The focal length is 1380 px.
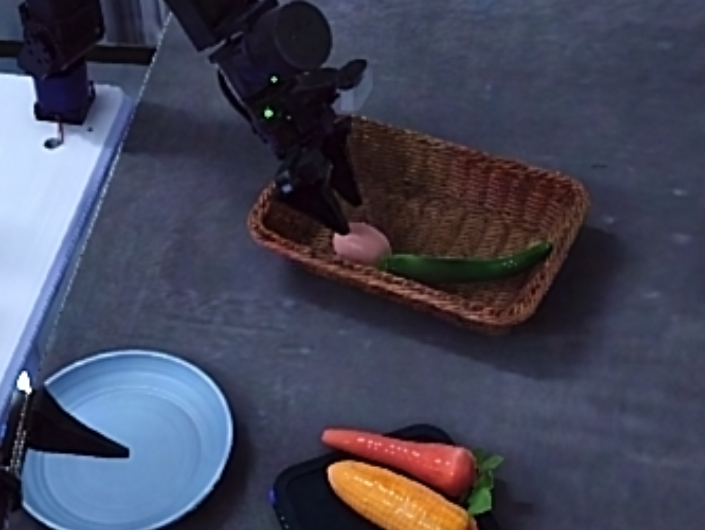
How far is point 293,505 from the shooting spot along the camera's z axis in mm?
1160

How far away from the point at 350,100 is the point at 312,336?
22.6 centimetres

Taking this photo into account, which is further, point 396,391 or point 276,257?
point 276,257

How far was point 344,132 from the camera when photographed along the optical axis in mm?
1312

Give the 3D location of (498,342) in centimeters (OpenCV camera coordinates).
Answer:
(13.3, 7.1, 128.0)

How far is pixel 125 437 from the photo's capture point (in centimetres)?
121.1

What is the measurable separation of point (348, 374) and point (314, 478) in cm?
11.9

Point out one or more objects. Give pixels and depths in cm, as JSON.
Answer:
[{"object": "yellow-orange vegetable", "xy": [407, 509], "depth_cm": 110.4}, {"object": "red carrot", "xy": [456, 478], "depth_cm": 112.9}, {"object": "green pepper", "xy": [462, 270], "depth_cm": 129.2}]

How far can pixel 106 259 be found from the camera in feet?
4.48

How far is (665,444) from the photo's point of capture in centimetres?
120.0

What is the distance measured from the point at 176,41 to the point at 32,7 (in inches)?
9.91

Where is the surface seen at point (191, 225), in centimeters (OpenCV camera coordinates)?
(-16.4, -4.0, 139.4)

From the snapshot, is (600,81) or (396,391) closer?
(396,391)

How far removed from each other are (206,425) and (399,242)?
27.8 cm

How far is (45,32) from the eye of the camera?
54.59 inches

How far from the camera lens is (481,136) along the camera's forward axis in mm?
1471

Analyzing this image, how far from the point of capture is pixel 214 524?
1.15 m

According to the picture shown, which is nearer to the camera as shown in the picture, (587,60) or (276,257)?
(276,257)
